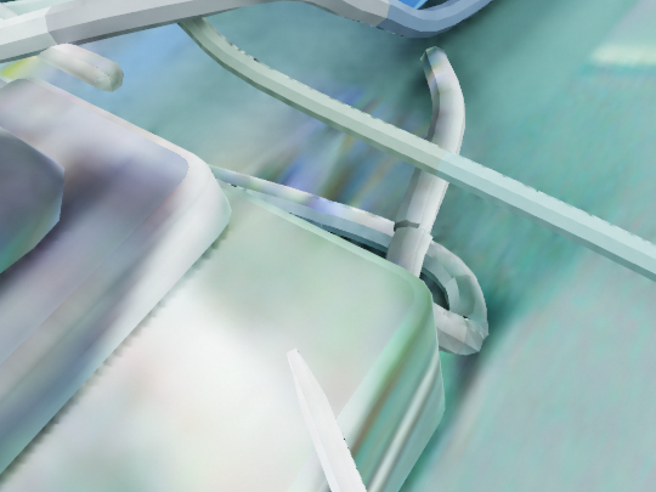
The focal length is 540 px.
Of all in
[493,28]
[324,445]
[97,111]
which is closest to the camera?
[324,445]

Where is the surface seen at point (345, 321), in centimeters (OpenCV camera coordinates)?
(0.2, 0.9, 6.6)

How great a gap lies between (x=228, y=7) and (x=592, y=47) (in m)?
0.103

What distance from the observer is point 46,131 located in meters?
0.082

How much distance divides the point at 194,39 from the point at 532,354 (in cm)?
8.4

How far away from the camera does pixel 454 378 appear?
0.102 metres

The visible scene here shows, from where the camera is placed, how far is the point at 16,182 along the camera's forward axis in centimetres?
6.2

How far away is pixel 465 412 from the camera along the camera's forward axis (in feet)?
0.323

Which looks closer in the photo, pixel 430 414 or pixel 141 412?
pixel 141 412

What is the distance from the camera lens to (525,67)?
0.145 m

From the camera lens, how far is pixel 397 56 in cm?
15.9

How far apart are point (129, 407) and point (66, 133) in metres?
0.042

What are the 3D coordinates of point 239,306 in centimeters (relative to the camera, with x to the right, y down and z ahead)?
(-1.1, 0.8, 7.1)

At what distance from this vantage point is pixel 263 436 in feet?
0.198

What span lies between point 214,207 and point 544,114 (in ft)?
0.314

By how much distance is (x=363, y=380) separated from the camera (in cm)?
6.1

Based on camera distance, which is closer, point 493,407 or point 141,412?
point 141,412

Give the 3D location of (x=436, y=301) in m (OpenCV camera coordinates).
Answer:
(0.022, 0.012, 0.112)

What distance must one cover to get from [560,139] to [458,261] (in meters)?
0.045

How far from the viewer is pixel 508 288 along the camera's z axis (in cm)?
11.0

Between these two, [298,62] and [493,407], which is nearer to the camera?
[493,407]

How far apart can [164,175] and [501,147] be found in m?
0.089

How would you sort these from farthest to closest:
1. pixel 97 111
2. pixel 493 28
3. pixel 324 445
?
pixel 493 28 → pixel 97 111 → pixel 324 445
